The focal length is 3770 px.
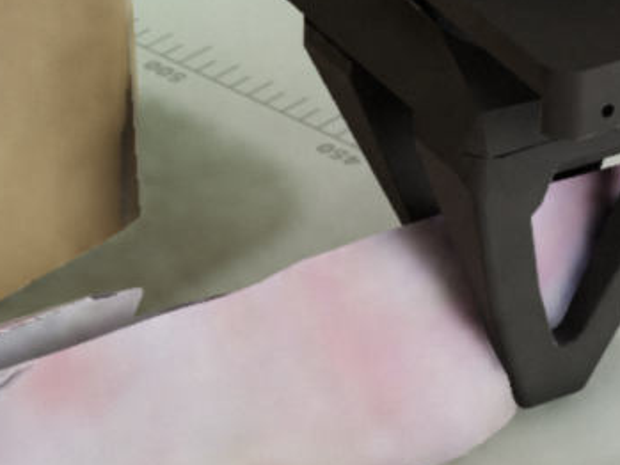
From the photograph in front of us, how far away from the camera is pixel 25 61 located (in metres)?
0.71

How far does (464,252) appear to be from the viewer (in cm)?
66.5

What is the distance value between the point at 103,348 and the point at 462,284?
0.243 ft

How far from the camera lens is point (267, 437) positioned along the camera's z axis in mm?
667

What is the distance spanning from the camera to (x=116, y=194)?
0.74m

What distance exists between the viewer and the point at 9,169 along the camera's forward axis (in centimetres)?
71.7

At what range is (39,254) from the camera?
732 millimetres

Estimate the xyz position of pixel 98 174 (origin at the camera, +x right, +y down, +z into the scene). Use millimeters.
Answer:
(-41, -11, 737)

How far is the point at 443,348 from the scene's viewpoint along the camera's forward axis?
2.238 ft

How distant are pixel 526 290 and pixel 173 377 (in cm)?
6.7

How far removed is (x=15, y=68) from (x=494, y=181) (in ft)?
0.38

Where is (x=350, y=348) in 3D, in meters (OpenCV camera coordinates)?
(0.007, 0.021, 0.672)

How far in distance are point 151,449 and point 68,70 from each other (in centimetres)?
9.7

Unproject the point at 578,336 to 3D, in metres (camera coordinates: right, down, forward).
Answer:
(0.049, 0.019, 0.691)

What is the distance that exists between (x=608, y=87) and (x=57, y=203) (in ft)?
0.52

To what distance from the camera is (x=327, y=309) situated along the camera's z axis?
0.67 m

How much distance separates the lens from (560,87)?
606 millimetres
